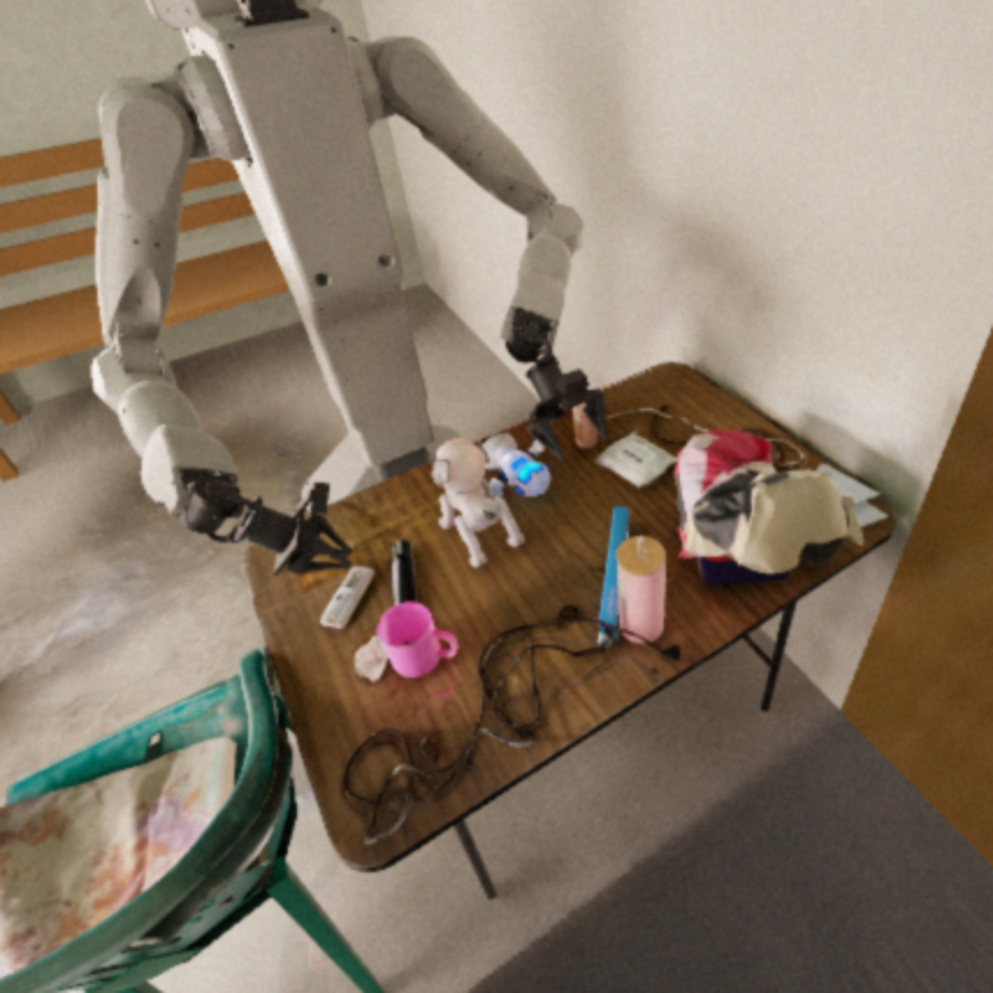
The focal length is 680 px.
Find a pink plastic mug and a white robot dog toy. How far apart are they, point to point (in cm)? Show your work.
Pink plastic mug: pixel (414, 655), depth ≈ 105.1 cm
White robot dog toy: pixel (451, 465), depth ≈ 119.6 cm
Gap in the image plane ≈ 29.3 cm
Depth gap = 119.6 - 105.1 = 14.5 cm
Distance = sqrt(gap in the image plane^2 + depth gap^2) = sqrt(29.3^2 + 14.5^2) = 32.7 cm
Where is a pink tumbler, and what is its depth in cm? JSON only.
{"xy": [639, 606], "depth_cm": 104.9}
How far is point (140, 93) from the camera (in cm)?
102.3
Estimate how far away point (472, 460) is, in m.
1.208
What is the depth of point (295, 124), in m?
1.078
